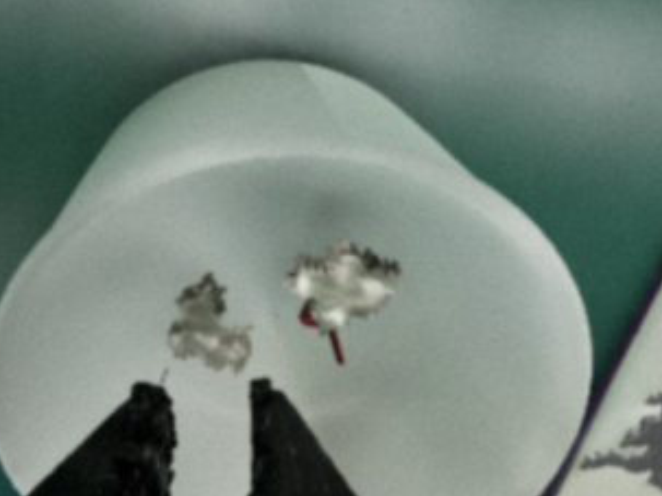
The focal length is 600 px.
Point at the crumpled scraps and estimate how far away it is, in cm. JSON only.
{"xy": [333, 280], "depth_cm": 10.3}
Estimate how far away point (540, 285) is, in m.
0.081
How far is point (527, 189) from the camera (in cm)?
14.0
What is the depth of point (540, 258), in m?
0.074
